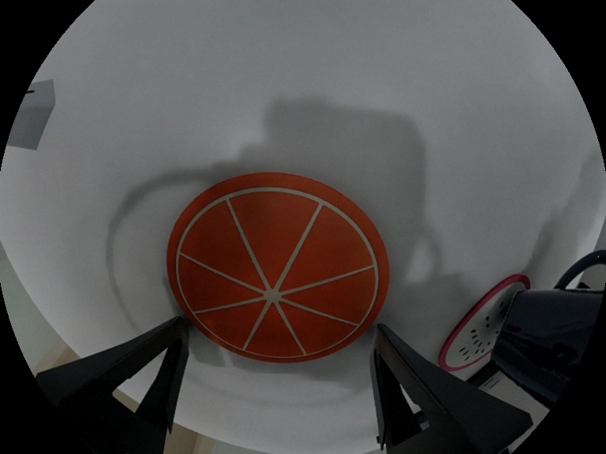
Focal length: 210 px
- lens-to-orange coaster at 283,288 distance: 8.3 centimetres
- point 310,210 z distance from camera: 7.2 centimetres
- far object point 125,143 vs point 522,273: Point 522,273
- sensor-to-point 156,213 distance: 7.5 centimetres
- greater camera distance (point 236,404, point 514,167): Point 236,404
